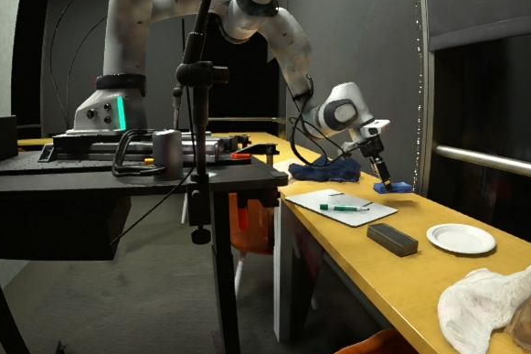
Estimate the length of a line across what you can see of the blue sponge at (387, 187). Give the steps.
Actual size ≈ 12.6 cm
Endpoints: (372, 187), (412, 187)
Size in pixels = 412 - 372 = 40 px
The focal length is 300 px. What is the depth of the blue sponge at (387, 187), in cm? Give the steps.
Distance from the camera = focal length * actual size / size in pixels = 300 * 12.6 / 40 = 94.5 cm
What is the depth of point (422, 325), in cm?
35.1
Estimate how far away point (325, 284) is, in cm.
172.6
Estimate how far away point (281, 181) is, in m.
0.540
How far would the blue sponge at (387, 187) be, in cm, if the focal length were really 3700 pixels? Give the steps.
Distance from the camera = focal length * actual size / size in pixels = 3700 * 12.6 / 40 = 1165.5 cm
